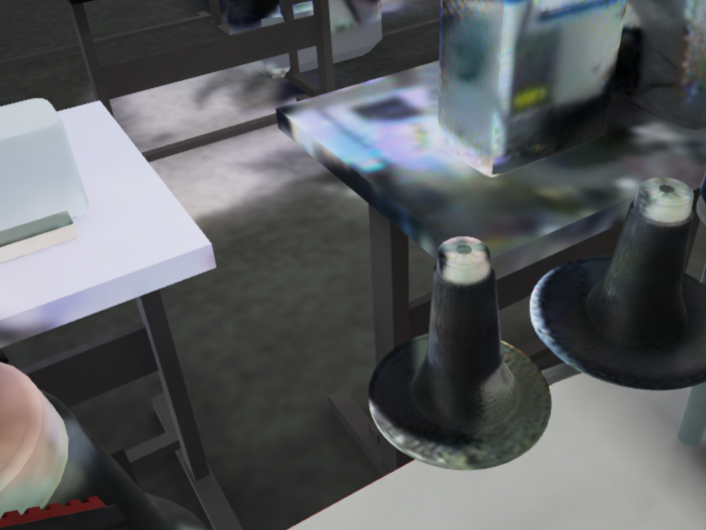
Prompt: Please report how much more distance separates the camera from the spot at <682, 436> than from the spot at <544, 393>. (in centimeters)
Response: 16.2

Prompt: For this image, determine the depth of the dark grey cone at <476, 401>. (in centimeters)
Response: 43.1

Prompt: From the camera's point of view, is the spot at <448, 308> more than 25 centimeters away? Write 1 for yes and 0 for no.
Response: 1

